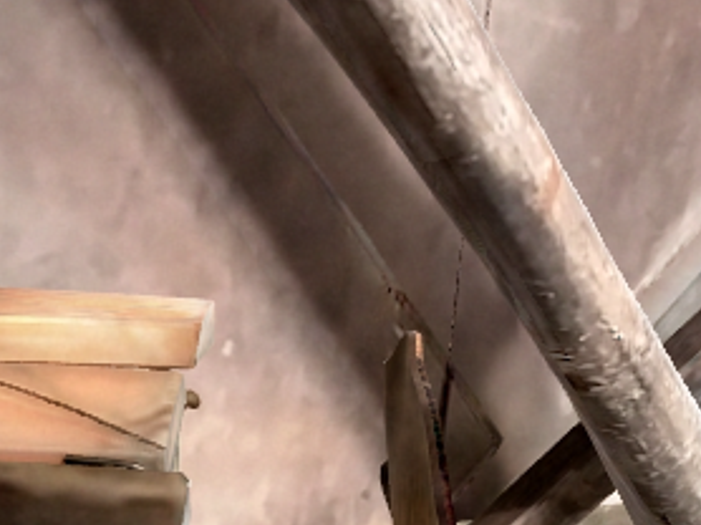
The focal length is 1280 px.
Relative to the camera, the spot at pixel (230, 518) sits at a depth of 69.7 centimeters.
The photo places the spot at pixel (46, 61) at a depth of 56.2 centimeters.
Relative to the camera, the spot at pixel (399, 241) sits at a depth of 64.4 centimeters.
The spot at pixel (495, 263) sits 55.2 centimeters from the camera.
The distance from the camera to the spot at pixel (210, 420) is 66.5 centimeters.
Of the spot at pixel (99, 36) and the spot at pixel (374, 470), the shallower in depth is the spot at pixel (99, 36).
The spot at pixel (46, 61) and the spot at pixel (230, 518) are 27.2 centimeters apart.
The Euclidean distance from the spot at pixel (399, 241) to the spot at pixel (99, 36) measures 17.8 centimeters.
